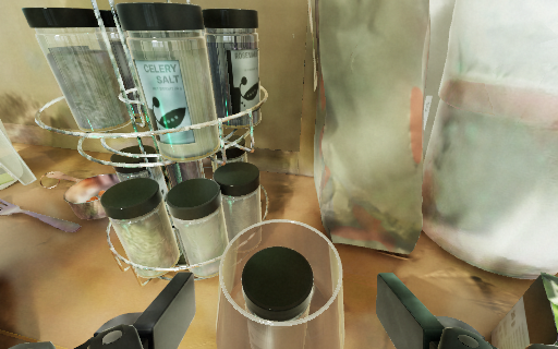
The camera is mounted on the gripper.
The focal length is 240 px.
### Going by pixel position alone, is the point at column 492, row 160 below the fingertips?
No.

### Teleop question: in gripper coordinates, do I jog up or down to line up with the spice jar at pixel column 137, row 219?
To aim directly at the spice jar at pixel column 137, row 219, the end effector must shift, in its own frame, up.

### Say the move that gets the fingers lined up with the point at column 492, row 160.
18.3 cm right and 5.9 cm up should do it.

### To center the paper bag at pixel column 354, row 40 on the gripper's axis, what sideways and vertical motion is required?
Needs 5.7 cm right and 15.5 cm up to point at the paper bag at pixel column 354, row 40.

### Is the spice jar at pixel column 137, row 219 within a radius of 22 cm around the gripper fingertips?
yes

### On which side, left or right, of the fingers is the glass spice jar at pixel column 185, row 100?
Hmm, left.

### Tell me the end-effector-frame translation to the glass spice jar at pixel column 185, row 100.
The TCP reaches the glass spice jar at pixel column 185, row 100 after a tool-frame translation of 6.0 cm left, 9.7 cm up and 2.8 cm forward.

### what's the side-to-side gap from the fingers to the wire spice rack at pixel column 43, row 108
Roughly 18.0 cm left.

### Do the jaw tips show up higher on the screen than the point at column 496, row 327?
Yes.

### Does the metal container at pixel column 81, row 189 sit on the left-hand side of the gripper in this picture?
yes

